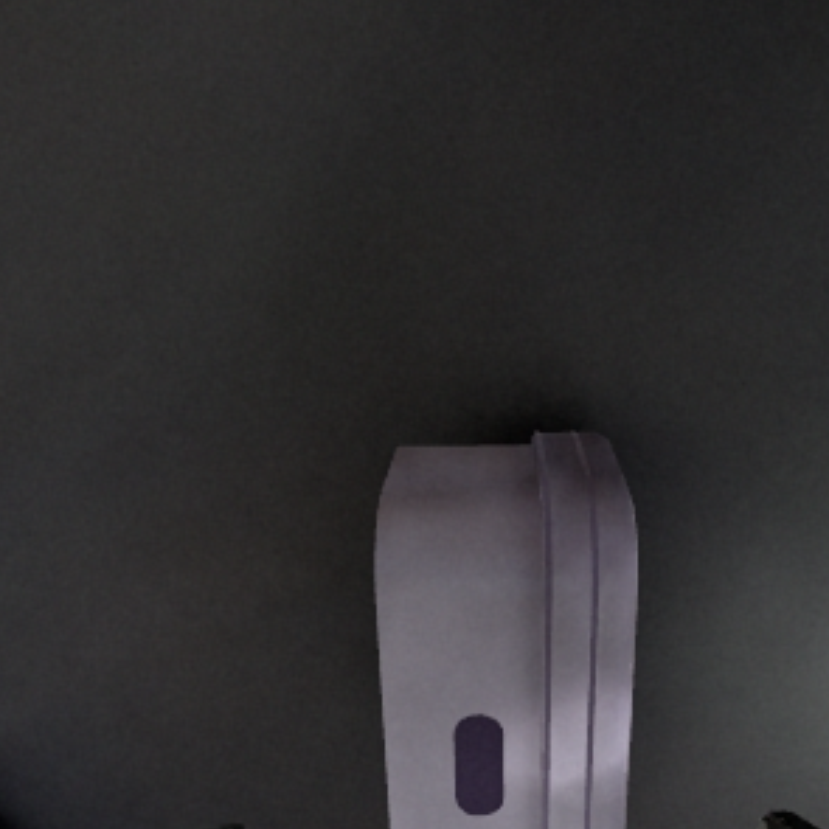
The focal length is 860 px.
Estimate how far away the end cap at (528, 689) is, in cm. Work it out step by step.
True size ≈ 3.2 cm
Edge pixels: (382, 689), (632, 689)
Size in the image = 632 - 382 = 250 px
Distance from the camera = focal length · true size / size in the image = 860 · 3.2 / 250 = 11.0 cm
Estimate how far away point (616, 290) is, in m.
0.132
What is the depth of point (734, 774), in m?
0.153
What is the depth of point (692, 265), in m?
0.127
